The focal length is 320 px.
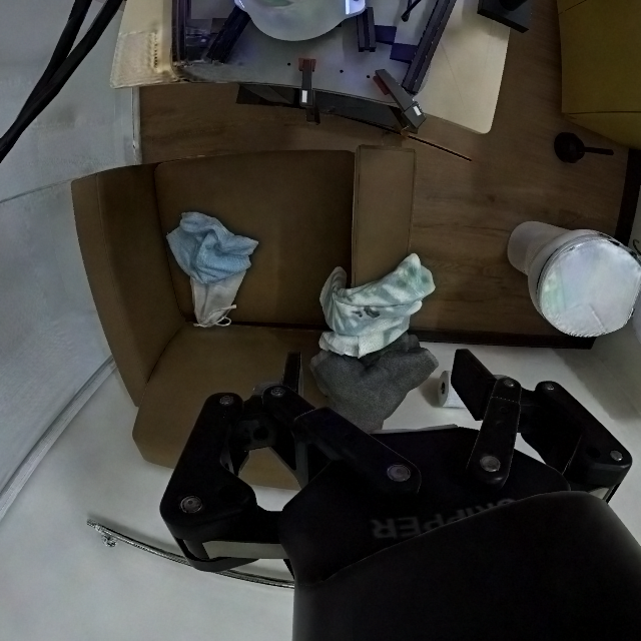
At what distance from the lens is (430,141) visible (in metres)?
1.018

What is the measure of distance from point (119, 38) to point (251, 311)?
794 mm

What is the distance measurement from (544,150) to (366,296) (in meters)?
1.128

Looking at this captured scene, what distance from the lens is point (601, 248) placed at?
0.690 metres

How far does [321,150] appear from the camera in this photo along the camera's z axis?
698mm

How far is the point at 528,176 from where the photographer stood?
1014 millimetres

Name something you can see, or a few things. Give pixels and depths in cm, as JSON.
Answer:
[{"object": "light blue cloth", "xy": [193, 235], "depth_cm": 76.8}, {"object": "plunger", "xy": [568, 141], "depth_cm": 83.8}, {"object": "small beige drawstring bag", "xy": [215, 294], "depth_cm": 84.5}]

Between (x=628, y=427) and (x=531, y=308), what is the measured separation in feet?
2.426

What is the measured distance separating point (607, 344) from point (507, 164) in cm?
101.9

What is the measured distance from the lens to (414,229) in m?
1.202

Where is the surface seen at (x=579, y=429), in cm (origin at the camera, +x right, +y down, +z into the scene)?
(9.2, 3.8, 8.1)

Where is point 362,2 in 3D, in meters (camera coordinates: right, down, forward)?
(0.057, -0.433, 0.271)

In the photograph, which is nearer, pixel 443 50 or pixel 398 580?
pixel 398 580

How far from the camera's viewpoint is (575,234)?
736mm

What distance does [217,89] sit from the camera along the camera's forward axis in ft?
3.211

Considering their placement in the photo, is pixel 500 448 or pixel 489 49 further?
pixel 489 49

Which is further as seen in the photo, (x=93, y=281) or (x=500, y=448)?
(x=93, y=281)

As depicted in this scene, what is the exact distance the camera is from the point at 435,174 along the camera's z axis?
1.080 metres
